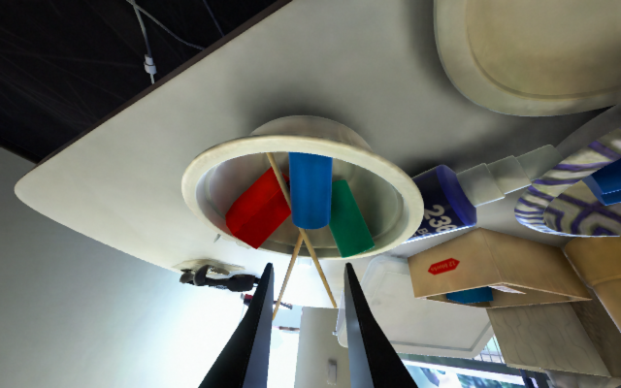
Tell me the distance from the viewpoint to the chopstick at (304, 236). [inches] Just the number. 6.9
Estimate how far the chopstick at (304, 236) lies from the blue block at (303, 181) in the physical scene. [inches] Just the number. 2.6
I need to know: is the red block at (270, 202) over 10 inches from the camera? no
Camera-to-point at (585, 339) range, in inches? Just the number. 9.0
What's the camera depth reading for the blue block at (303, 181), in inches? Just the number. 5.0
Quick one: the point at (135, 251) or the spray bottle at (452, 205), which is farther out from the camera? point at (135, 251)
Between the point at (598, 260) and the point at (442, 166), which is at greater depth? point at (598, 260)
